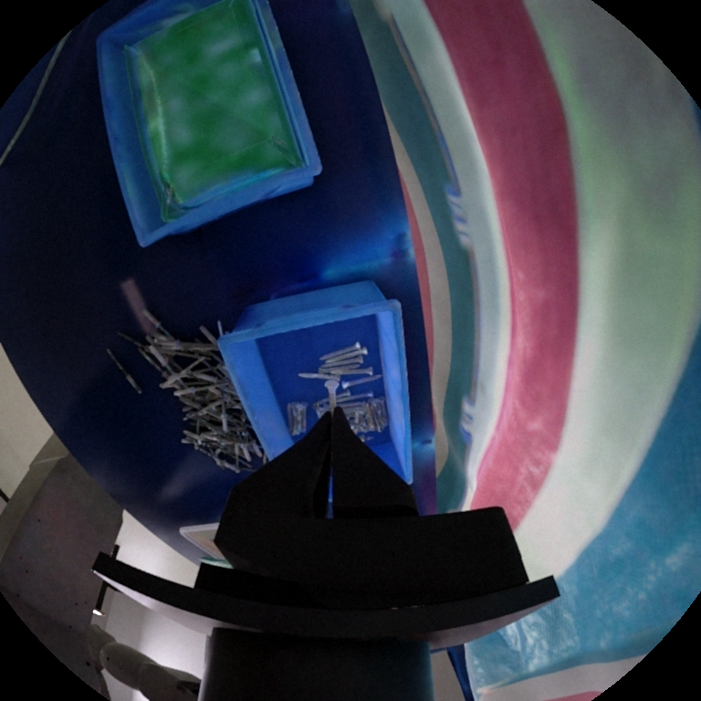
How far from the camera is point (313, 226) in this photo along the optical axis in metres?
0.165

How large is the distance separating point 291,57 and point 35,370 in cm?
35.4

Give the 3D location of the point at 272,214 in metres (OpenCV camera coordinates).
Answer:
(-0.047, -0.081, 0.158)

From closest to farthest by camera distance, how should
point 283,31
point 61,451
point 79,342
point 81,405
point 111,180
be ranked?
point 283,31 < point 111,180 < point 79,342 < point 81,405 < point 61,451

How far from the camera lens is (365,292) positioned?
6.47 inches

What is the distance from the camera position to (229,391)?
0.659 feet

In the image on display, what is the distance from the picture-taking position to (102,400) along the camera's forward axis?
0.199 metres

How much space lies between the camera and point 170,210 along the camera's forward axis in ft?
0.393

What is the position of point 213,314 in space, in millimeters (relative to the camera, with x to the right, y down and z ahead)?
(-92, -24, 181)

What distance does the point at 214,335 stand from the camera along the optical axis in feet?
0.617

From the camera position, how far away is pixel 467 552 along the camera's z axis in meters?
0.049

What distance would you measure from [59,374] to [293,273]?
9.95 inches

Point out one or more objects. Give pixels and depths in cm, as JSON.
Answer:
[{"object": "blue bin", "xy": [261, 334], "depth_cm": 13.8}]

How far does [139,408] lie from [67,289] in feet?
0.395

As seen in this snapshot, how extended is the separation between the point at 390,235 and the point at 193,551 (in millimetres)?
493

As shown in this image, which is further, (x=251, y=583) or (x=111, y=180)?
(x=111, y=180)

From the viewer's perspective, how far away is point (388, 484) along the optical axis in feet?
0.214

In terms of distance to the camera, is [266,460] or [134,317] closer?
[134,317]
